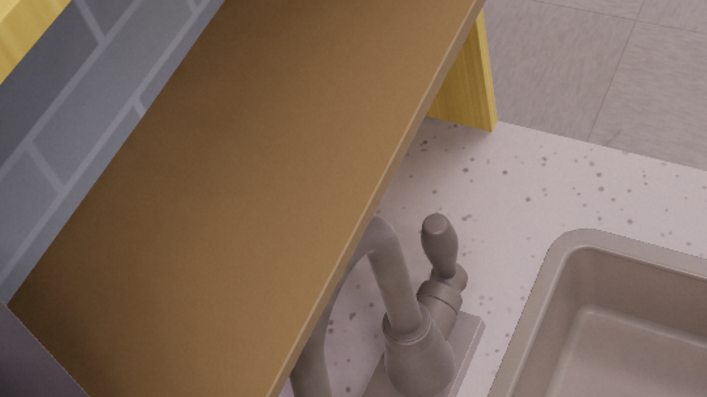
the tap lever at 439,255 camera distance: 60 centimetres
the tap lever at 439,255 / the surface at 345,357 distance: 11 centimetres
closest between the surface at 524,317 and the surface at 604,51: The surface at 524,317
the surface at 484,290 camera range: 68 centimetres
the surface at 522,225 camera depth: 70 centimetres
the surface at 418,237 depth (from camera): 71 centimetres
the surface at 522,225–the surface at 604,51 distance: 94 centimetres
